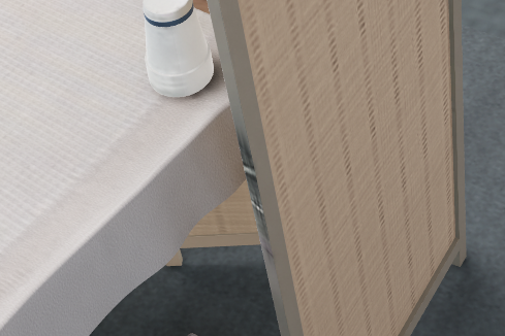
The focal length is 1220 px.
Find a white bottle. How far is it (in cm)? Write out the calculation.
Position in the image: (169, 63)
Edge pixels: (144, 59), (209, 45)
Apparent size = √((209 − 144)² + (59 − 45)²) = 66 px
True size ≈ 7.4 cm
Depth = focal length × true size / apparent size = 1220 × 7.4 / 66 = 136.8 cm
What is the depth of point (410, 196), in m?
1.707
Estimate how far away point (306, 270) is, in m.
1.445
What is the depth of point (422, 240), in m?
1.818
